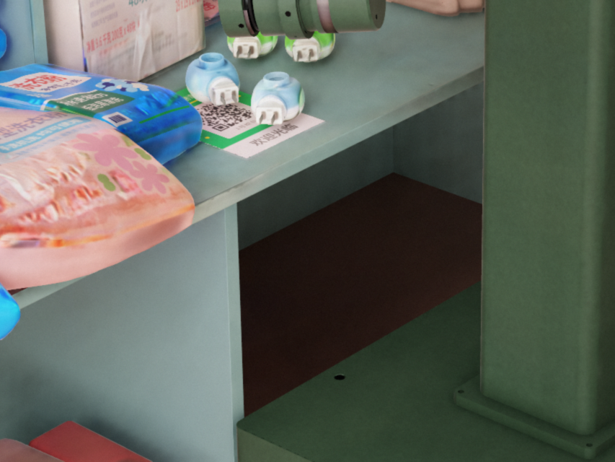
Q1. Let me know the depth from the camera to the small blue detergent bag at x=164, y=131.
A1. 2.54 m

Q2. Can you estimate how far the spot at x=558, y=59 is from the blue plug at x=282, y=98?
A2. 0.34 m

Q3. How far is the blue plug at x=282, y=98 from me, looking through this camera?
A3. 2.63 m

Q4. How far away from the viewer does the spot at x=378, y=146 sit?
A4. 3.72 m

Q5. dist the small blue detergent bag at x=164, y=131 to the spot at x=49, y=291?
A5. 0.26 m

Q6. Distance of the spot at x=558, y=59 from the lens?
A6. 2.42 m

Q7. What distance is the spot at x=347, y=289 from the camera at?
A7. 3.44 m

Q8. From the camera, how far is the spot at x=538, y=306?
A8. 2.55 m

